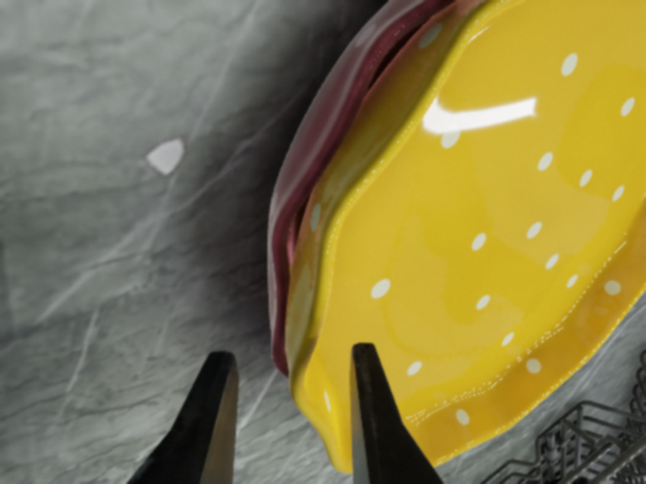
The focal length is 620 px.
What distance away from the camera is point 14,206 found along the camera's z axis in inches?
5.61

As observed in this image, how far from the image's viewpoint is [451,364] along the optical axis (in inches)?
9.30

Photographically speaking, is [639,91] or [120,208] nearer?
[120,208]

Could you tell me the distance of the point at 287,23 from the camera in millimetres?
152

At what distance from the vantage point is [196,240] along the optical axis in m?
0.177

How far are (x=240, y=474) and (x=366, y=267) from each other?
5.39 inches

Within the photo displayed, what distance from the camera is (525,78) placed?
17.1 cm

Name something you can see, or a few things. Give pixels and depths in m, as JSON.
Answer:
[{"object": "wire dish rack", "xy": [632, 458], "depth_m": 0.361}]

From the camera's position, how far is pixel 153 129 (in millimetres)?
150

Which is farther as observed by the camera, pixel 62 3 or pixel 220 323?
pixel 220 323

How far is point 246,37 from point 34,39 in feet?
0.154

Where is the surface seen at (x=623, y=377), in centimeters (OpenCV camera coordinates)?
(23.3, 10.5, 48.3)

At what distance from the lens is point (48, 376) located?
177 millimetres

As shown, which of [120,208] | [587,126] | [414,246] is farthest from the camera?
[587,126]

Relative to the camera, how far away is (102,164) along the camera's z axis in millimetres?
148

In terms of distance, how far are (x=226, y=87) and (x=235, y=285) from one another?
6.7 centimetres

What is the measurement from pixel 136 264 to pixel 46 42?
0.065 m

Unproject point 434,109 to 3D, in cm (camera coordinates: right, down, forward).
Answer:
(2.8, -3.4, 15.7)
